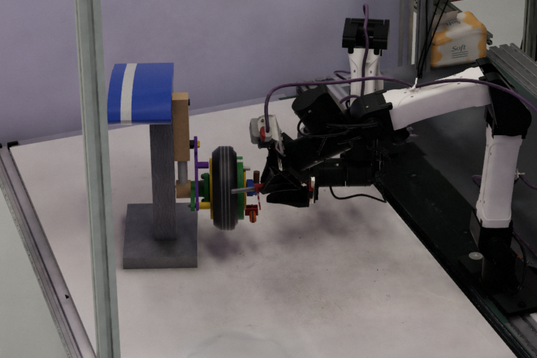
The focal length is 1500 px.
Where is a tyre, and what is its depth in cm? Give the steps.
Location: (222, 178)
Edge pixels: (224, 146), (225, 231)
Apparent size = √((225 - 224)² + (231 - 146)²) = 85 px
Actual size ≈ 16.4 cm
Distance from the camera = focal length × actual size / apparent size = 1500 × 16.4 / 85 = 289.4 cm
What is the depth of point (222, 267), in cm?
292.4
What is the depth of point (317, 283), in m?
2.869
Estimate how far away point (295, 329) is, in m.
2.739
